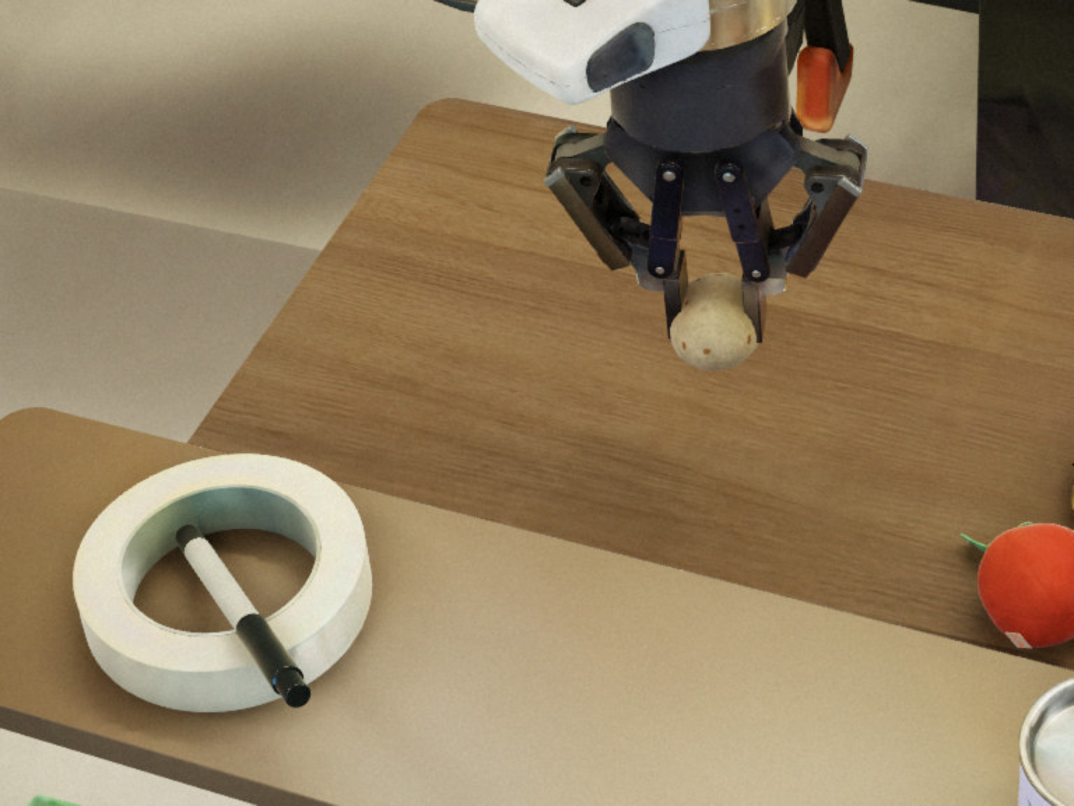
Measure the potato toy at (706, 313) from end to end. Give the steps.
Physical span ~ 4.4 cm
Edge pixels: (697, 278), (722, 369)
Span in pixels = sqrt((722 - 697)**2 + (369 - 278)**2) = 94 px
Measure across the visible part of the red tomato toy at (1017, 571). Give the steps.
Physical span ~ 5.2 cm
Edge pixels: (1017, 526), (1017, 647)
Span in pixels = 647 - 526 = 121 px
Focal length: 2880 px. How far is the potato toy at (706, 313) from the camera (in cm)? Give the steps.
Depth = focal length * physical span / span in pixels = 2880 * 4.4 / 94 = 134.8 cm
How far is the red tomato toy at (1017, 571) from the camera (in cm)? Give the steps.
Depth = focal length * physical span / span in pixels = 2880 * 5.2 / 121 = 123.8 cm
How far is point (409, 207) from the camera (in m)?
1.489
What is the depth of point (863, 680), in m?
1.066
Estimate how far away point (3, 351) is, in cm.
251.7
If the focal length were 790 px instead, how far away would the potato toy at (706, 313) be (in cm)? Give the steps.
Depth = focal length * physical span / span in pixels = 790 * 4.4 / 94 = 37.0 cm
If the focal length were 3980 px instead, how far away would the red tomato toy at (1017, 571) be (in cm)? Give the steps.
Depth = focal length * physical span / span in pixels = 3980 * 5.2 / 121 = 171.0 cm
